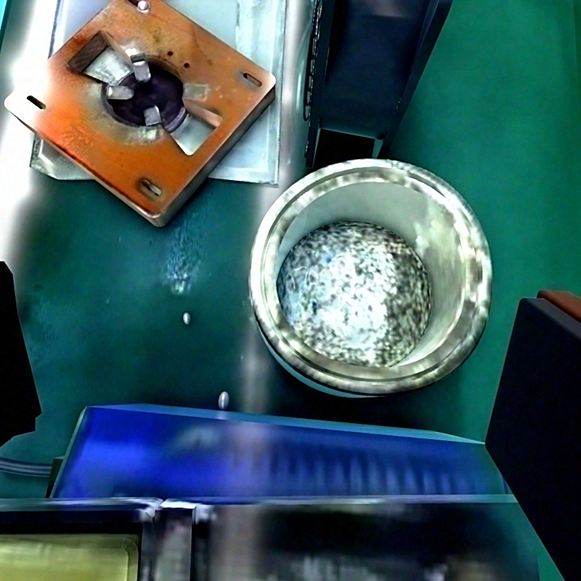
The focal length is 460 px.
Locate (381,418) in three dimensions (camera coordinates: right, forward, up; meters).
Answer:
(0.045, 0.226, -0.063)

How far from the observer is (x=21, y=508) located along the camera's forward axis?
4.88 inches

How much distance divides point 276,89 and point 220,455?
0.674 ft

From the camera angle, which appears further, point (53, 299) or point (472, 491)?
point (53, 299)

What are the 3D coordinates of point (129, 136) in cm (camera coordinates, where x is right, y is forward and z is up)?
(-8.5, 24.0, 8.1)

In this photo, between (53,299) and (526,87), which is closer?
(53,299)

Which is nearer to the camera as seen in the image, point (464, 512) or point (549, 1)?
point (464, 512)

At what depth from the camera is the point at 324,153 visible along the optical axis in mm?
257

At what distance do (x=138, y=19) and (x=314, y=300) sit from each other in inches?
7.37

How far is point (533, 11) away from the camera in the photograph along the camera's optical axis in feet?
0.924

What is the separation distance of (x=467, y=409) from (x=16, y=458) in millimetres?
220

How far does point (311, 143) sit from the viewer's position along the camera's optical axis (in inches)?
8.92

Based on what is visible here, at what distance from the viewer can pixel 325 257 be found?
0.234m

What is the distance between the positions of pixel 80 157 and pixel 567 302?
0.240m

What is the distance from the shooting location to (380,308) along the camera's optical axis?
0.225m

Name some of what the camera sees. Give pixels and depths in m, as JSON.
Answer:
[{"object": "black fan", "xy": [357, 95], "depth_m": 0.186}, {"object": "round open container", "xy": [397, 265], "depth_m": 0.235}, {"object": "orange fixture board", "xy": [88, 99], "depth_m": 0.245}]

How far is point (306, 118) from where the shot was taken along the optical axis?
0.234 meters

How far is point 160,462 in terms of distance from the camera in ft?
0.479
